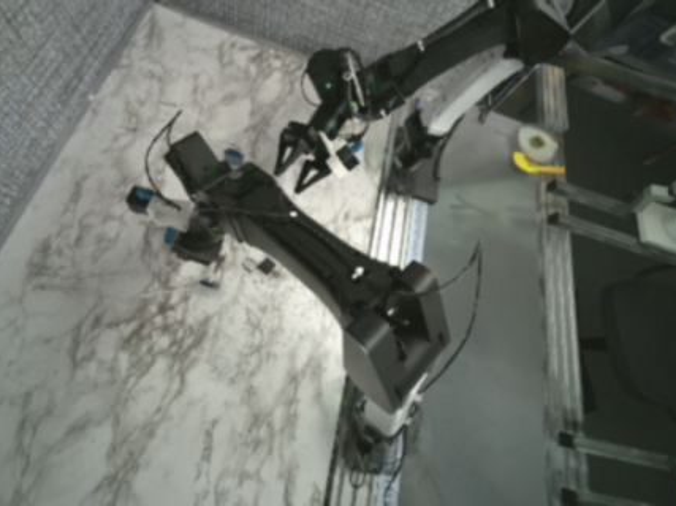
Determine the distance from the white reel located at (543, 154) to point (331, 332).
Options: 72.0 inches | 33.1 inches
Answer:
33.1 inches
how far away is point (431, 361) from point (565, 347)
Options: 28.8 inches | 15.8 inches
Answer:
28.8 inches
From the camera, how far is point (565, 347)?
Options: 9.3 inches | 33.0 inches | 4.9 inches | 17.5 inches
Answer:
33.0 inches
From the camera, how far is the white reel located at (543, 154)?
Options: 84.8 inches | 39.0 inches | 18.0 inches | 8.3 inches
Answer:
39.0 inches
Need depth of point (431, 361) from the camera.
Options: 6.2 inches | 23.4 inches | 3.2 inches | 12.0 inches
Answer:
12.0 inches
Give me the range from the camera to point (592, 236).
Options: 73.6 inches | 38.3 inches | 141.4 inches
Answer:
38.3 inches
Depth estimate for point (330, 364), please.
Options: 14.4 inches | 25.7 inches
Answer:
25.7 inches
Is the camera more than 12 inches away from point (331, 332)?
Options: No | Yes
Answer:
Yes
